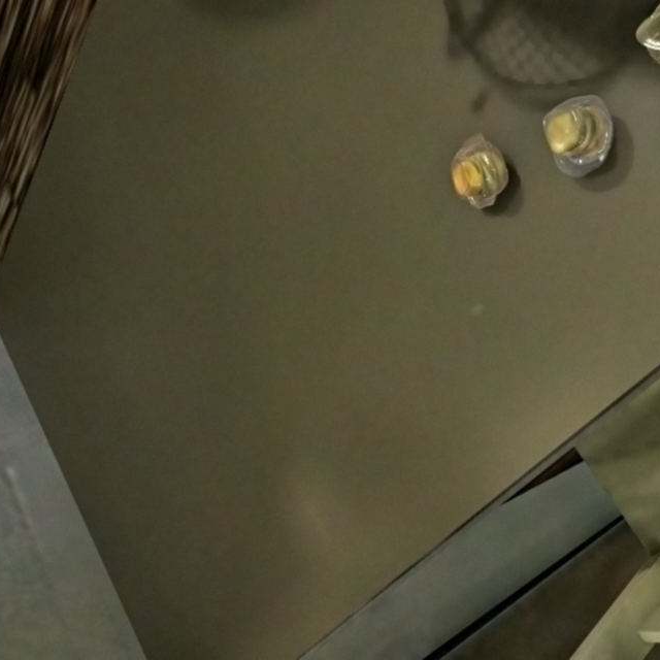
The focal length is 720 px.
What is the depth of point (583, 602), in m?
1.069
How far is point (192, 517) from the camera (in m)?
0.743
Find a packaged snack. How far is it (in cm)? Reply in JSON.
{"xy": [579, 133], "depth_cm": 39.5}
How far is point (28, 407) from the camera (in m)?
1.562
